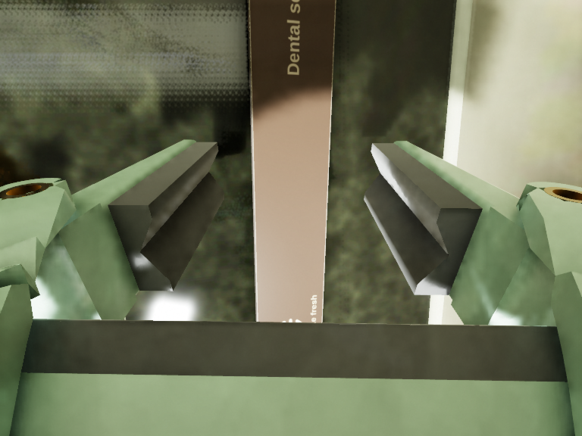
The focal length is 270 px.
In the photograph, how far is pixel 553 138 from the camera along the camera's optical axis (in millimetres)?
94

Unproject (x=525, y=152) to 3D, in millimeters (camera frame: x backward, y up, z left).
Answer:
(-104, 26, -91)

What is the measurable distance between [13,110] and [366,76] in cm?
14.6

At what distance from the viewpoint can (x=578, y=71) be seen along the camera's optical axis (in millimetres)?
85

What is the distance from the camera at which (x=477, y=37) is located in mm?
119

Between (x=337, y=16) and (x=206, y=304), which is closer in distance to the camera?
(x=337, y=16)

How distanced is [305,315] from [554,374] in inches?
4.36

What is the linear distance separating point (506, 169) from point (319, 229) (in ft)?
0.271

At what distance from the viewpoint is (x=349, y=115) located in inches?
4.98

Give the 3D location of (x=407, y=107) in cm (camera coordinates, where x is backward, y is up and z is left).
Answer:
(-13.0, 5.4, -5.7)

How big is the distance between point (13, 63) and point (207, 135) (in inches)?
2.85

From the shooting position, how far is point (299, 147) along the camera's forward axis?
106 mm

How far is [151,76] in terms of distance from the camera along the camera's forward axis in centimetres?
10.8

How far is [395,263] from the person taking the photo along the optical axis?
0.496ft

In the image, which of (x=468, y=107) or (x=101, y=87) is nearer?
(x=101, y=87)

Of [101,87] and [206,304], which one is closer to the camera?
[101,87]

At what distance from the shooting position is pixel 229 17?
0.355 ft
